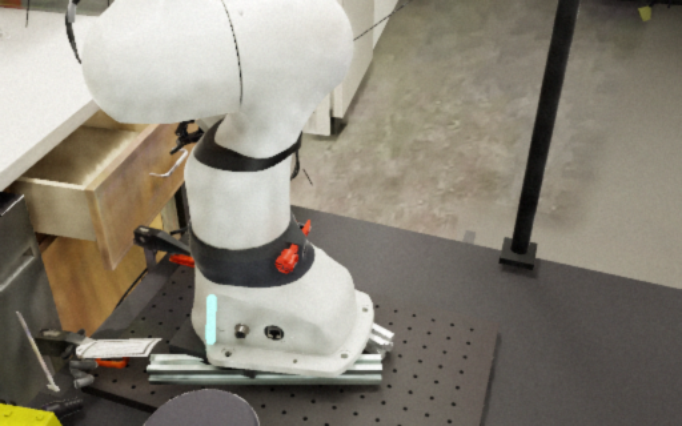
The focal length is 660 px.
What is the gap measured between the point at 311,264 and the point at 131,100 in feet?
0.915

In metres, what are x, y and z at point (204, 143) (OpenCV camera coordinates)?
(-0.139, -0.071, 0.670)

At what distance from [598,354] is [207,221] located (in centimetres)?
52.5

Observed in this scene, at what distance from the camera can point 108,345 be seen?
2.542ft

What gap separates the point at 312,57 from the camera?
1.990 feet

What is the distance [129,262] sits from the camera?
5.079 feet

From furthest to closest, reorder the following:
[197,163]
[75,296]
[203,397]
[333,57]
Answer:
[75,296] > [197,163] > [333,57] > [203,397]

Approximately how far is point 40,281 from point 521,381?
2.792 ft

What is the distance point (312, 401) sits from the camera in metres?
0.752

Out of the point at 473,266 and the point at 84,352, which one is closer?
the point at 84,352

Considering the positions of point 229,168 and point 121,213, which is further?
point 121,213

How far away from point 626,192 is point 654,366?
1.968 meters

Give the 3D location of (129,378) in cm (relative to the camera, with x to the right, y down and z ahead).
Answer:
(-24.9, 19.5, 77.3)

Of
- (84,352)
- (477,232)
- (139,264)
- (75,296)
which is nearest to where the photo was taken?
(84,352)

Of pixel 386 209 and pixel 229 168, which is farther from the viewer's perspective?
pixel 386 209

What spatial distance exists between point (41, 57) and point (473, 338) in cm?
112.7

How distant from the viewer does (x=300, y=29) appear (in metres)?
0.596

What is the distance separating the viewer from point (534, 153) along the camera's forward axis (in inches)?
34.60

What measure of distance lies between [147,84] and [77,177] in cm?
85.5

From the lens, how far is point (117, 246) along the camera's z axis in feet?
3.837

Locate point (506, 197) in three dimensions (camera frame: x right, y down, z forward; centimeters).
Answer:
(65.2, -6.0, 258.1)

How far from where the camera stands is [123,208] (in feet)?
3.836

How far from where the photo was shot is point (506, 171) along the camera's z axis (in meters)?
2.747
